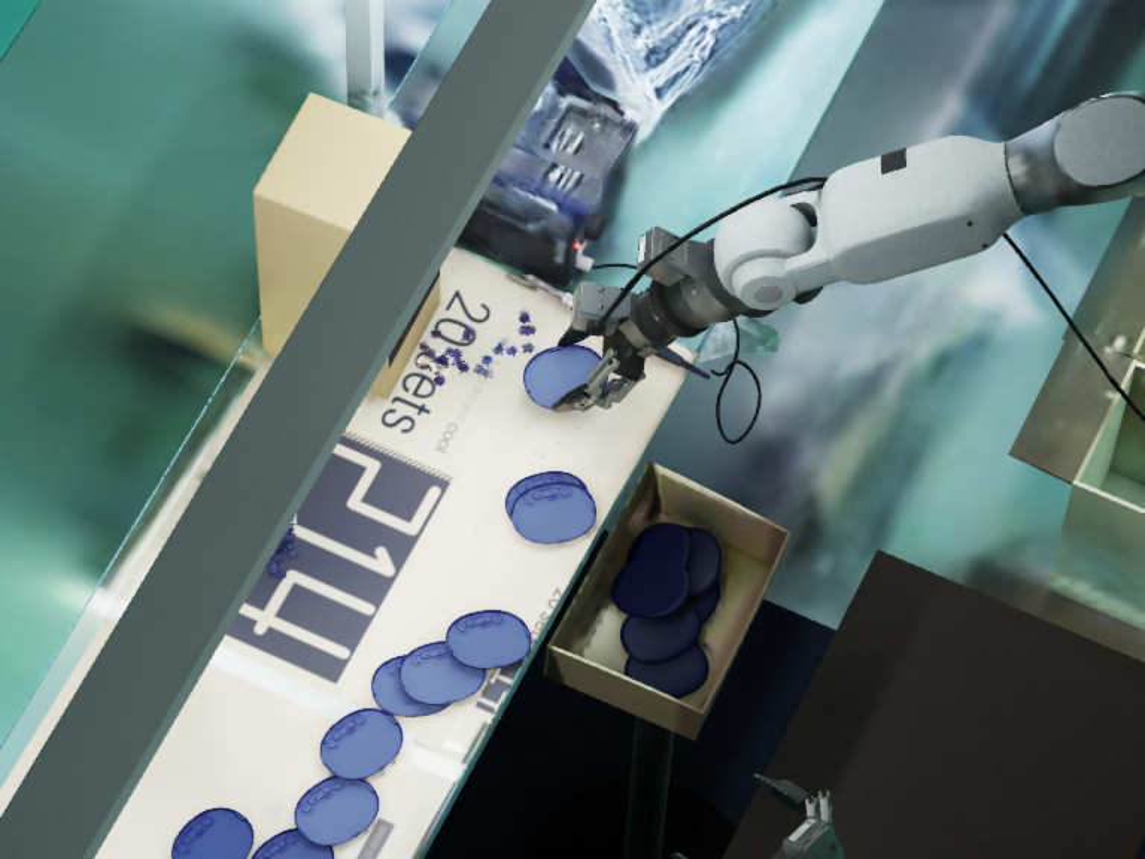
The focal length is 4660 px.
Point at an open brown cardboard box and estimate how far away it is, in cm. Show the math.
Location: (752, 545)
Edge pixels: (614, 706), (717, 493)
Size in the image = sqrt((717 - 614)**2 + (706 - 493)**2) = 237 px
True size ~ 23.4 cm
Distance from the camera = focal length * true size / size in the image = 4660 * 23.4 / 237 = 460.1 cm
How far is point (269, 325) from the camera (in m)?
4.48
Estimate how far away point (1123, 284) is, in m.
5.21
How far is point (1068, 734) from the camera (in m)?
4.67
